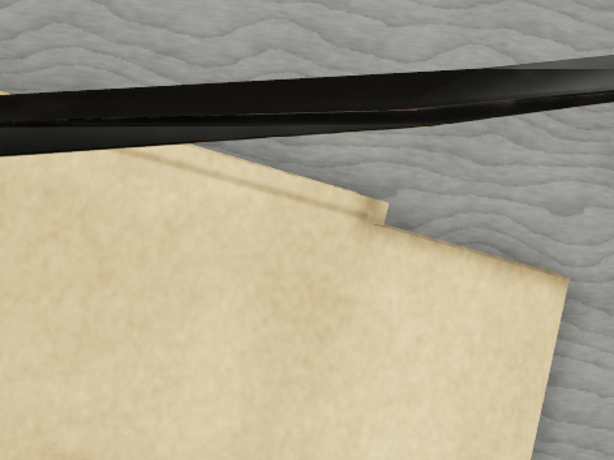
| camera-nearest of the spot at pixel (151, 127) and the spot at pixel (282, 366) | The spot at pixel (151, 127) |
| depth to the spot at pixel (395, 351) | 0.370 m |
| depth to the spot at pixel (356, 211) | 0.364 m |
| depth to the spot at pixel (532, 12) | 0.414 m |
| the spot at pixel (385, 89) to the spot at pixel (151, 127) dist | 0.028 m |
